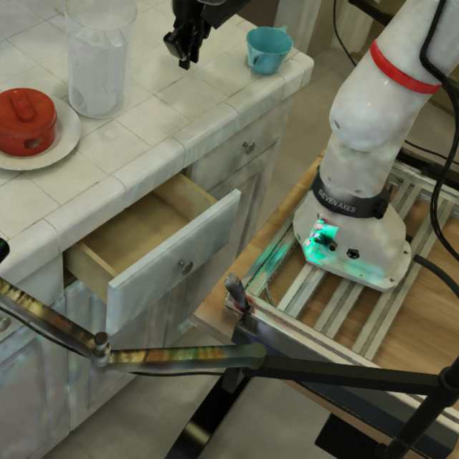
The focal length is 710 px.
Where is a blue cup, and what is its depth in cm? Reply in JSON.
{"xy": [262, 41], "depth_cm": 152.0}
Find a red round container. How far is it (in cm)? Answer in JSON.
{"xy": [34, 116], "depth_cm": 125.8}
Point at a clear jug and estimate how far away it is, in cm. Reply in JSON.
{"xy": [93, 94], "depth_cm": 132.5}
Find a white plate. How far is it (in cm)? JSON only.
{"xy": [59, 148], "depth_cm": 128.0}
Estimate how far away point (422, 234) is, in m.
1.351
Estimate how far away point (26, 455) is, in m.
1.688
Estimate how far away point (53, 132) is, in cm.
128.9
